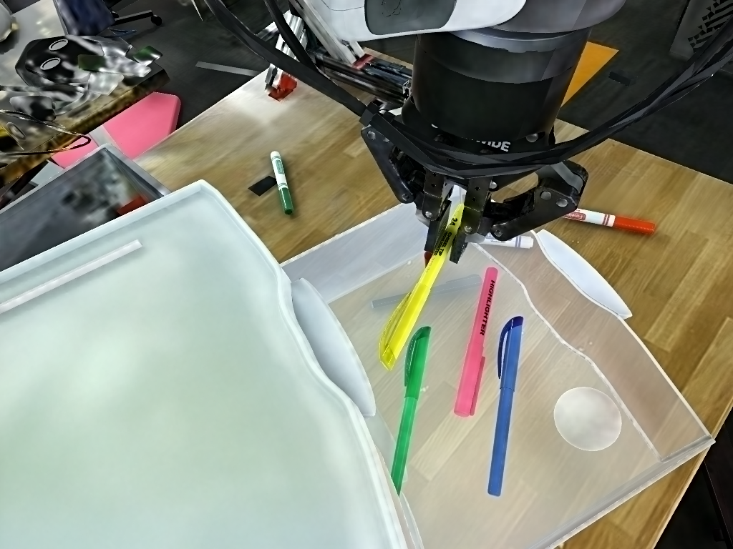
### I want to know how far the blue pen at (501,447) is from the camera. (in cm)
Around 31.7 cm.

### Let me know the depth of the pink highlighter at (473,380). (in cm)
Around 34.4 cm.

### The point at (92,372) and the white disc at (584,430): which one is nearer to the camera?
The point at (92,372).

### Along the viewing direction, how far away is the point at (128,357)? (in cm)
Around 22.4 cm.

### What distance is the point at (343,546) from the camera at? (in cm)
Around 16.4 cm.

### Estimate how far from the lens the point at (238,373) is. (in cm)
Around 21.1 cm.

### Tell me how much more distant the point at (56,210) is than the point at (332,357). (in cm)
Around 41.5 cm.

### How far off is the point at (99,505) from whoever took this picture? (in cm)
Around 18.6 cm.

